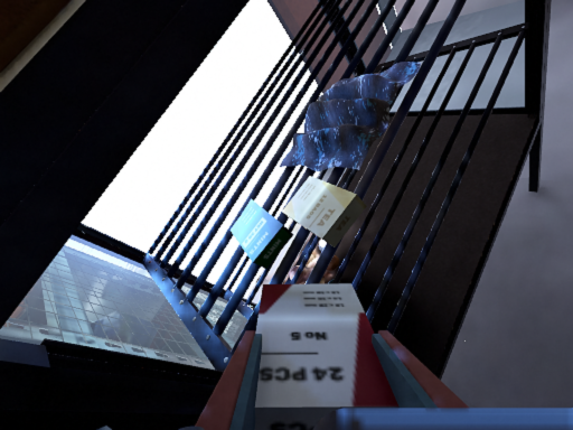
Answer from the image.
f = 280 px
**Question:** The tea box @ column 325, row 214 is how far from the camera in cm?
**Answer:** approximately 29.5 centimetres

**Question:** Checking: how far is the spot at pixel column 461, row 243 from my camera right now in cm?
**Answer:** approximately 70.4 centimetres

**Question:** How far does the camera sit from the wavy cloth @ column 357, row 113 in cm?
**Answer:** approximately 35.5 centimetres

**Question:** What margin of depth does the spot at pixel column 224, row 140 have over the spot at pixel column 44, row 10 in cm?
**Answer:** approximately 58.7 centimetres

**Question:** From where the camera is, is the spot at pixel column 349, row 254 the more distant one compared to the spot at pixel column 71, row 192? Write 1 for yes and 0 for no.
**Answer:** 1

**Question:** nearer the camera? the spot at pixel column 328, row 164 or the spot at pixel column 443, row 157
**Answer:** the spot at pixel column 328, row 164

